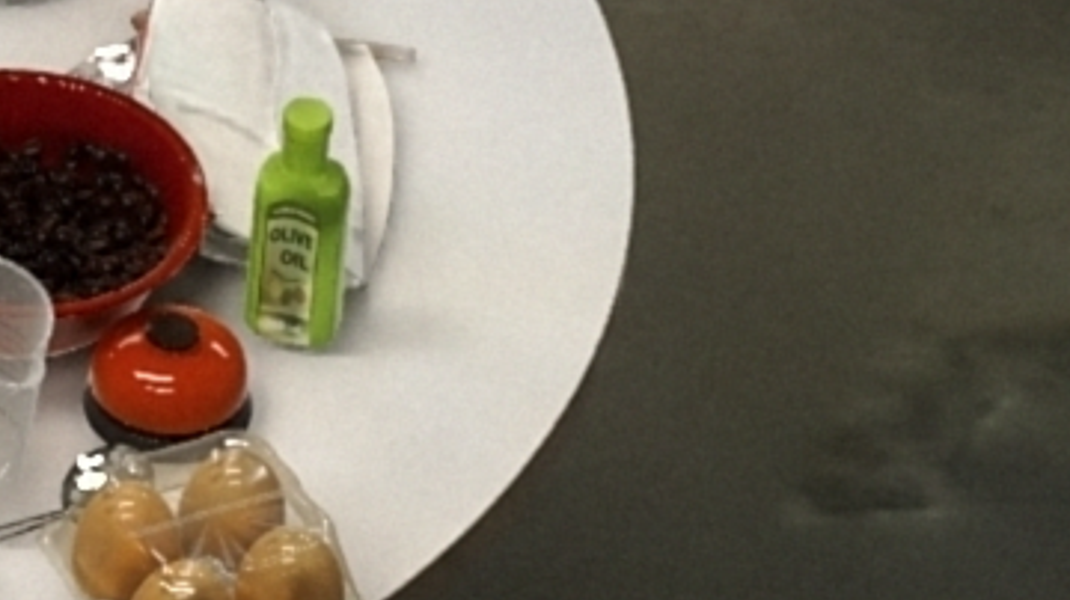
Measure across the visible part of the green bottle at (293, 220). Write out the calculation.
Actual span ≈ 4.0 cm
Edge pixels: (253, 217), (347, 225)
Apparent span = √((347 − 253)² + (225 − 217)²) = 94 px
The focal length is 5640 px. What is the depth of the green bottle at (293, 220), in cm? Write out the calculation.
Distance = focal length × actual span ÷ apparent span = 5640 × 4.0 ÷ 94 = 240.0 cm
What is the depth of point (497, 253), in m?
2.458
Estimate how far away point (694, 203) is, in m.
3.644
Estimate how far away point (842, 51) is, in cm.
378.0
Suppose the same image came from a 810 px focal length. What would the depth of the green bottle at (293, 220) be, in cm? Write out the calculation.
Distance = focal length × actual span ÷ apparent span = 810 × 4.0 ÷ 94 = 34.5 cm
